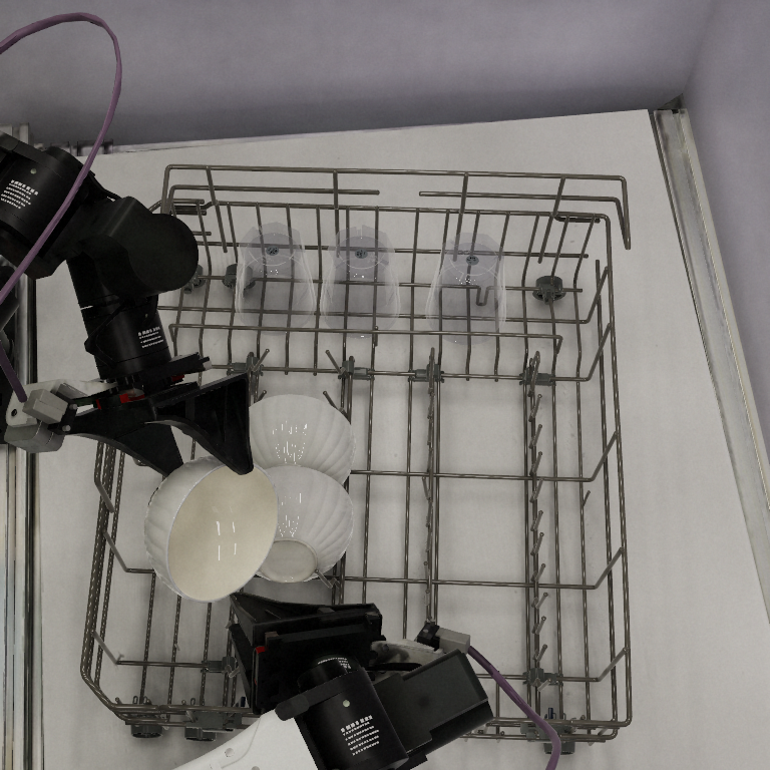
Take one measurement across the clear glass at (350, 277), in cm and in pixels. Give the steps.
Real size ≈ 7.5 cm
Opposite edges: (322, 277), (398, 277)
Apparent size = 398 − 322 = 76 px
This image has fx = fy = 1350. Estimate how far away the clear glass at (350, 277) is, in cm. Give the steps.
Distance = focal length × real size / apparent size = 1350 × 7.5 / 76 = 133.2 cm
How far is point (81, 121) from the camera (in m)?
1.541
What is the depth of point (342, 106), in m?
1.563
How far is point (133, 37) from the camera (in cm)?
141.7
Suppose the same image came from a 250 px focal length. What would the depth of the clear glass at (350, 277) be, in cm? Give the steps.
Distance = focal length × real size / apparent size = 250 × 7.5 / 76 = 24.7 cm
